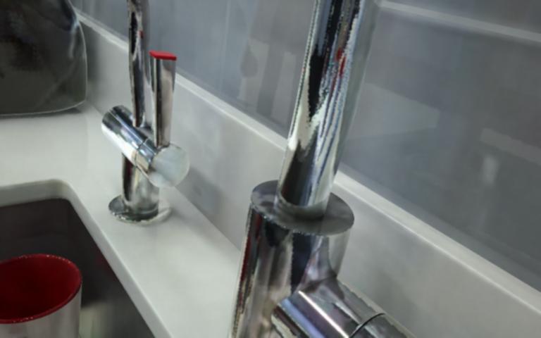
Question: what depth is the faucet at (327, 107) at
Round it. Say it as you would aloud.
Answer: Twenty centimetres.

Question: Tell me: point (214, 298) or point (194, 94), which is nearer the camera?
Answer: Point (214, 298).

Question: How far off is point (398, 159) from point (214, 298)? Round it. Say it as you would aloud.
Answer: Sixteen centimetres.

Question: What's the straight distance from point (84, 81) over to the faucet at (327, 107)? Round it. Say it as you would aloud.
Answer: Fifty centimetres.

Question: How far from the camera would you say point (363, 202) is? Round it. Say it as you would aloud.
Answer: Twenty-seven centimetres.

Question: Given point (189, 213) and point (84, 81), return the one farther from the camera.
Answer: Point (84, 81).

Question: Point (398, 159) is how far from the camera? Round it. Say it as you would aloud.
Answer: Twenty-six centimetres.

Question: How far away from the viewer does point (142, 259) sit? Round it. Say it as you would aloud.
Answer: Thirty-six centimetres.

